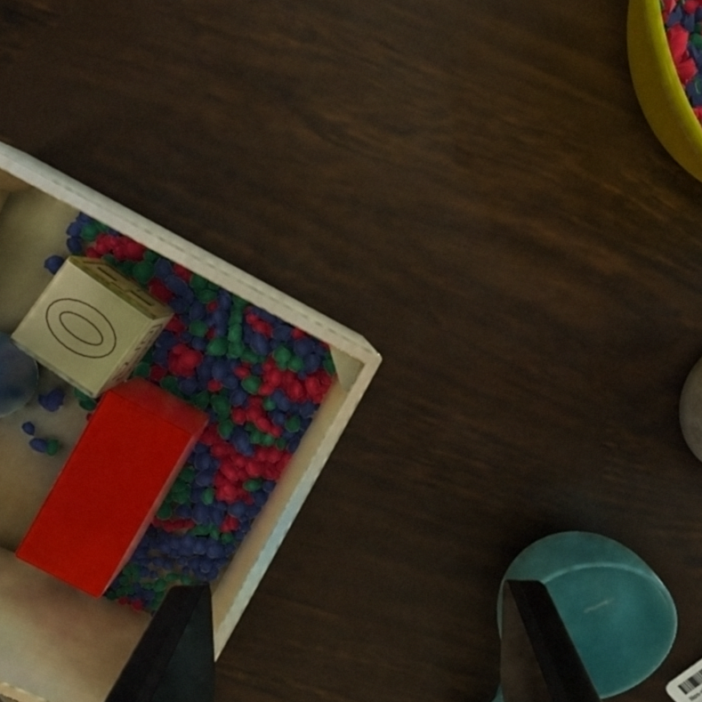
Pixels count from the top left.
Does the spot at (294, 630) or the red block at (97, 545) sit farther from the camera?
The spot at (294, 630).

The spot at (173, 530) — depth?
Roughly 8.9 inches.

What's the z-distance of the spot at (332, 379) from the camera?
Roughly 8.7 inches.

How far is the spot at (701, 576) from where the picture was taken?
Roughly 9.7 inches.

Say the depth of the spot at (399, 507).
Roughly 9.3 inches.

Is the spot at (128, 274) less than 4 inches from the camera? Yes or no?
No.

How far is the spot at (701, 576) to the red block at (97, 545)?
Roughly 9.0 inches.

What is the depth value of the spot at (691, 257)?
Roughly 9.1 inches.

